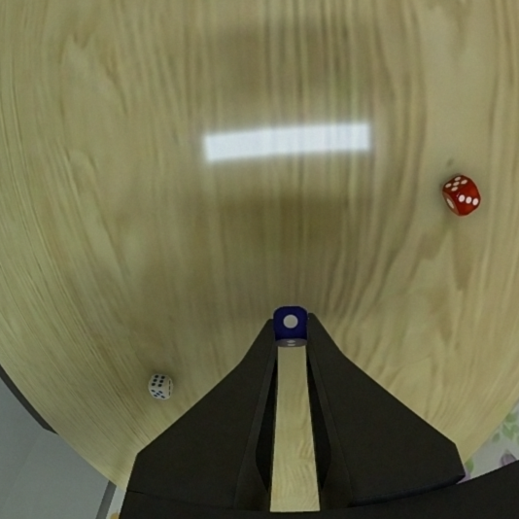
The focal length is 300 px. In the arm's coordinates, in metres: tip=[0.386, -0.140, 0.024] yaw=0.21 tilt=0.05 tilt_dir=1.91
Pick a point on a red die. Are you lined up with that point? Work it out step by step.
Red die: pixel (460, 203)
Spot straight below the gripper: (290, 274)
Offset right in the image ≈ 0.078 m
Offset up in the image ≈ 0.040 m
Image right, in the arm's axes = (cos(yaw), sin(yaw)) = (cos(0.21), sin(0.21)) = (0.978, 0.208)
Image up, in the arm's axes = (-sin(yaw), cos(yaw)) = (-0.208, 0.978)
Move = offset right × image right + offset up × image up = 0.078 × (0.978, 0.208) + 0.040 × (-0.208, 0.978) = (0.068, 0.055) m
Goal = tip + move = (0.386, -0.140) + (0.068, 0.055) = (0.454, -0.085) m
Length of the move = √(0.068² + 0.055²) = 0.087 m
Lined up (within 0.02 m)? 0.087 ≥ 0.02, so no
